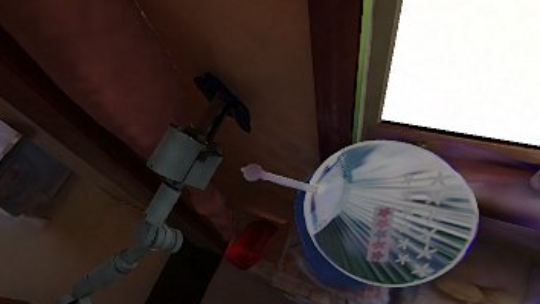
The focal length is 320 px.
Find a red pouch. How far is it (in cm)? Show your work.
Position in the image: (243, 245)
Edges: (235, 266), (268, 221)
Size in pixels = sqrt((268 - 235)**2 + (266 - 221)**2) = 56 px
Actual size ~ 21.1 cm
Depth = focal length * actual size / size in pixels = 320 * 21.1 / 56 = 120.6 cm
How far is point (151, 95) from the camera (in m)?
0.591
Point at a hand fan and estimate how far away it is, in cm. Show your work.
Position in the image: (363, 208)
Edges: (350, 145), (378, 285)
Size in pixels = sqrt((378 - 350)**2 + (285 - 145)**2) = 143 px
Actual size ~ 26.6 cm
Depth = focal length * actual size / size in pixels = 320 * 26.6 / 143 = 59.5 cm
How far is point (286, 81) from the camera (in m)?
0.576
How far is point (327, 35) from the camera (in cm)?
43.8
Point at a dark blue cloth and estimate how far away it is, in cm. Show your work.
Position in the image: (217, 84)
Edges: (199, 76), (251, 128)
Size in pixels = sqrt((251 - 199)**2 + (128 - 76)**2) = 74 px
Actual size ~ 14.9 cm
Depth = focal length * actual size / size in pixels = 320 * 14.9 / 74 = 64.4 cm
